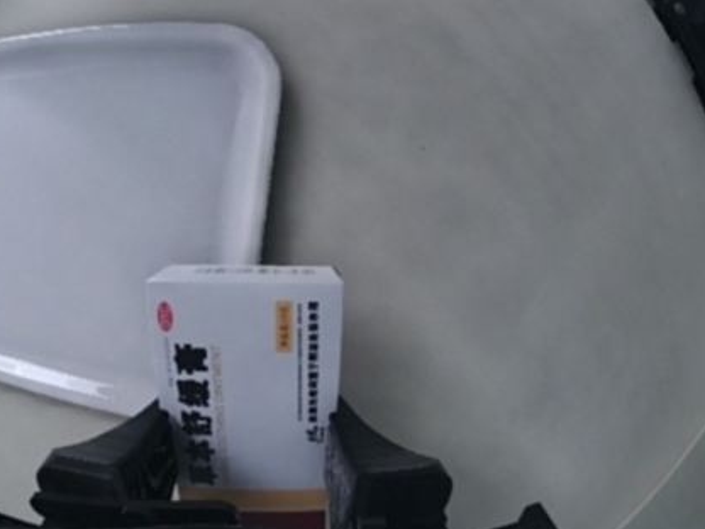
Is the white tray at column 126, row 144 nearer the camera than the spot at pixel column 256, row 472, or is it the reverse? spot at pixel column 256, row 472
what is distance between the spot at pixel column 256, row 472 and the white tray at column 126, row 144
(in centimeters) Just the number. 15.1
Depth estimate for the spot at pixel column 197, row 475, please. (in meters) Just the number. 0.116
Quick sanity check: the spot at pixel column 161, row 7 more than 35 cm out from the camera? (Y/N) N
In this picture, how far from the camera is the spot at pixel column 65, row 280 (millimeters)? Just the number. 153
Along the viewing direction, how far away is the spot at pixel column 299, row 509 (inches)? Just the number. 5.0
